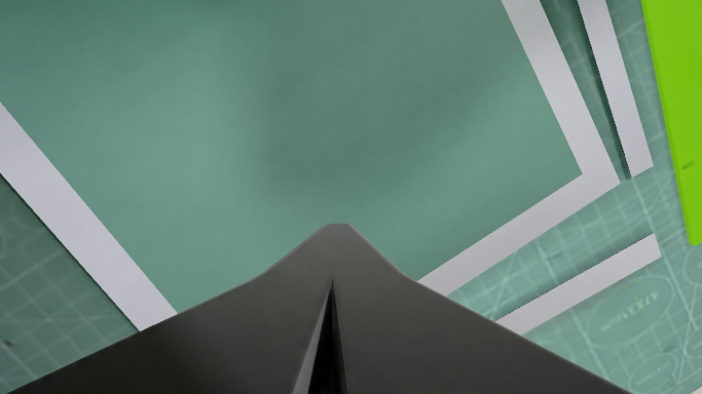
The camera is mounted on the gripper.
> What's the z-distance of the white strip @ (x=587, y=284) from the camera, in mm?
Estimated at 335 mm.
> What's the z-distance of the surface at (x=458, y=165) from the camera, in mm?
Estimated at 299 mm.
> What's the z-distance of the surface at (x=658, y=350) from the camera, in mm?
Estimated at 362 mm.
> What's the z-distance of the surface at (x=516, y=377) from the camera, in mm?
Estimated at 44 mm.
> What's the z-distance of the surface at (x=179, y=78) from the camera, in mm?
Estimated at 262 mm.
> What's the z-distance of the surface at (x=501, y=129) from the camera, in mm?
Estimated at 298 mm.
